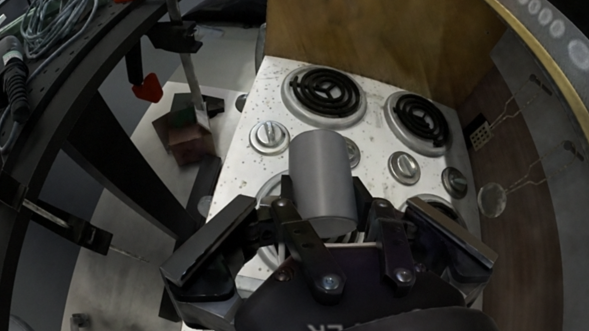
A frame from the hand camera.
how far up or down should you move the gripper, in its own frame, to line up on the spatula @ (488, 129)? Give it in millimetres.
33 up

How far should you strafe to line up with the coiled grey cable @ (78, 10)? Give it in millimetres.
251 left

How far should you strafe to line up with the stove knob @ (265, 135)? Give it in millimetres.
45 left

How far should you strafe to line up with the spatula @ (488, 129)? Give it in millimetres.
247 right

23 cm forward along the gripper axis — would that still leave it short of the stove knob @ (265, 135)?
No

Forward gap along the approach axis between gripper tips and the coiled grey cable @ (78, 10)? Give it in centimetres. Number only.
8.2

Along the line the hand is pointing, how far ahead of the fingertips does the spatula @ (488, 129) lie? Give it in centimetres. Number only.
9.7

